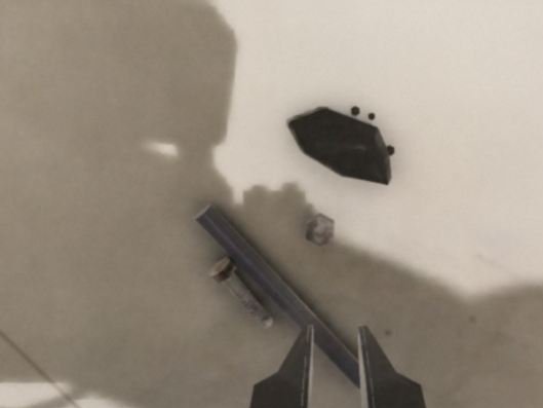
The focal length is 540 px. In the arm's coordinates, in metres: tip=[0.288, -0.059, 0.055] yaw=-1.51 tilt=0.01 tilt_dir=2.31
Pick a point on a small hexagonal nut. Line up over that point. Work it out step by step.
Small hexagonal nut: at (310, 234)
Where the gripper would land: (334, 240)
Offset right in the image ≈ -0.010 m
Offset up in the image ≈ 0.006 m
Image right, in the arm's axes = (cos(yaw), sin(yaw)) = (cos(-1.51), sin(-1.51)) = (0.061, -0.998)
Image up, in the arm's axes = (-sin(yaw), cos(yaw)) = (0.998, 0.061)
Move = offset right × image right + offset up × image up = -0.010 × (0.061, -0.998) + 0.006 × (0.998, 0.061) = (0.005, 0.010) m
New position = tip + move = (0.288, -0.059) + (0.005, 0.010) = (0.293, -0.049) m
Length of the move = √(0.005² + 0.010²) = 0.011 m
Lined up before the move (within 0.02 m)? 0.011 < 0.02, so yes
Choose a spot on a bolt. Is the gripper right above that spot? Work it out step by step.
Bolt: at (225, 273)
Where the gripper would land: (334, 240)
Offset right in the image ≈ -0.042 m
Offset up in the image ≈ -0.008 m
Image right, in the arm's axes = (cos(yaw), sin(yaw)) = (cos(-1.51), sin(-1.51)) = (0.061, -0.998)
Image up, in the arm's axes = (-sin(yaw), cos(yaw)) = (0.998, 0.061)
Move = offset right × image right + offset up × image up = -0.042 × (0.061, -0.998) + (-0.008) × (0.998, 0.061) = (-0.011, 0.041) m
New position = tip + move = (0.288, -0.059) + (-0.011, 0.041) = (0.277, -0.018) m
Length of the move = √((-0.011)² + 0.041²) = 0.042 m
Lined up (within 0.02 m)? 0.042 ≥ 0.02, so no
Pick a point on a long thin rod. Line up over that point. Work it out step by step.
Long thin rod: at (297, 314)
Where the gripper would land: (334, 240)
Offset right in the image ≈ -0.015 m
Offset up in the image ≈ -0.028 m
Image right, in the arm's axes = (cos(yaw), sin(yaw)) = (cos(-1.51), sin(-1.51)) = (0.061, -0.998)
Image up, in the arm's axes = (-sin(yaw), cos(yaw)) = (0.998, 0.061)
Move = offset right × image right + offset up × image up = -0.015 × (0.061, -0.998) + (-0.028) × (0.998, 0.061) = (-0.029, 0.013) m
New position = tip + move = (0.288, -0.059) + (-0.029, 0.013) = (0.259, -0.046) m
Length of the move = √((-0.029)² + 0.013²) = 0.032 m
Lined up before the move (within 0.02 m)? 0.032 ≥ 0.02, so no
